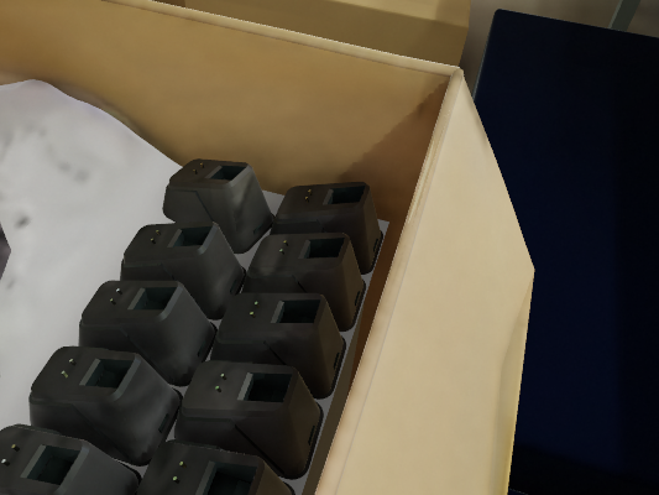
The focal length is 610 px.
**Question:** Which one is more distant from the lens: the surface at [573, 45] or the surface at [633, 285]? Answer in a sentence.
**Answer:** It's the surface at [573, 45].

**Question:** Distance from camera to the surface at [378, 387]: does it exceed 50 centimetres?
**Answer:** no

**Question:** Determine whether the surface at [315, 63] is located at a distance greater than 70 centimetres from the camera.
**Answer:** no

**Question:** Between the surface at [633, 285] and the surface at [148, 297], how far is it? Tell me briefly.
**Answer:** Roughly 69.7 centimetres.

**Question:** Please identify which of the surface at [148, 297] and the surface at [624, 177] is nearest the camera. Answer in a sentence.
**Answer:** The nearer one is the surface at [148, 297].

